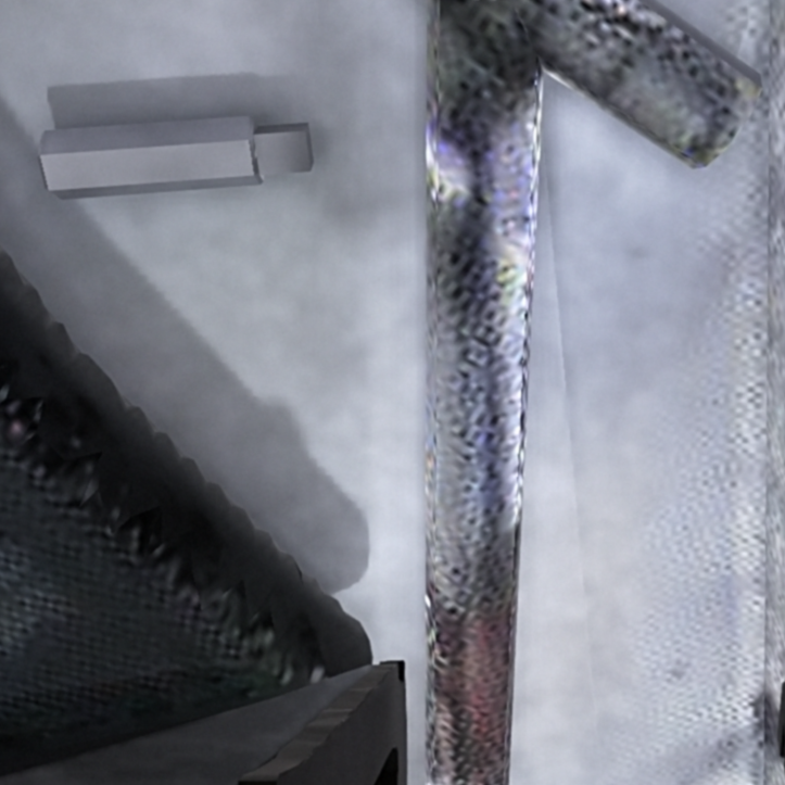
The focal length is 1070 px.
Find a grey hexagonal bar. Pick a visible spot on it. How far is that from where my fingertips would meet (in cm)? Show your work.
Where the fingertips would meet: at (595, 707), depth ≈ 13.4 cm
Grey hexagonal bar: at (207, 148), depth ≈ 16.5 cm
Forward = object depth − fingertip depth = 16.5 − 13.4 = 3.1 cm
Right of the fingertips ≈ -5.7 cm
Down from the fingertips ≈ -7.7 cm
Total distance = √(forward² + right² + down²) = √(3.1² + (-5.7)² + (-7.7)²) = 10.1 cm
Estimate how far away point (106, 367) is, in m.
0.19
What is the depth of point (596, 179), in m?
0.18
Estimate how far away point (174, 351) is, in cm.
19.0
